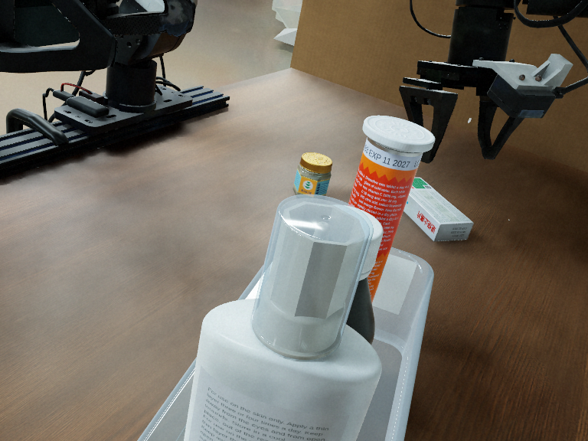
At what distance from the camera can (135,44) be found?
698 millimetres

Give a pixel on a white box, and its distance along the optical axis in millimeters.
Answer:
(438, 213), 712 millimeters

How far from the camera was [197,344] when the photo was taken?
1.528 ft

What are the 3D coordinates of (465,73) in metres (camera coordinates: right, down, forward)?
(0.164, -0.141, 0.559)

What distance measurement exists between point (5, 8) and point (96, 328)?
0.28m

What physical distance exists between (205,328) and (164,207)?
1.512 feet

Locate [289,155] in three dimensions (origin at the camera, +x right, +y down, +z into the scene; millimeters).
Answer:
(-6, -94, 841)

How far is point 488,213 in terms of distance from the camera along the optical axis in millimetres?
804

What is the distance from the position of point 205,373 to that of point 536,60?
100.2 cm

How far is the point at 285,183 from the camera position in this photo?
756 millimetres

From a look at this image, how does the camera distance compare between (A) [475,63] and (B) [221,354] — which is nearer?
(B) [221,354]

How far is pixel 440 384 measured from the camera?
1.584 feet

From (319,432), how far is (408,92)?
46.2 centimetres

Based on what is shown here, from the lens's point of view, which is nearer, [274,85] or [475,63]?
[475,63]

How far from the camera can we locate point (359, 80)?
1.20 m

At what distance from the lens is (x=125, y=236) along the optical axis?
576 mm

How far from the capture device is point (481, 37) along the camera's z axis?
1.856ft

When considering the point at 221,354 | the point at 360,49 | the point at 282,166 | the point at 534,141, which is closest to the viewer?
the point at 221,354
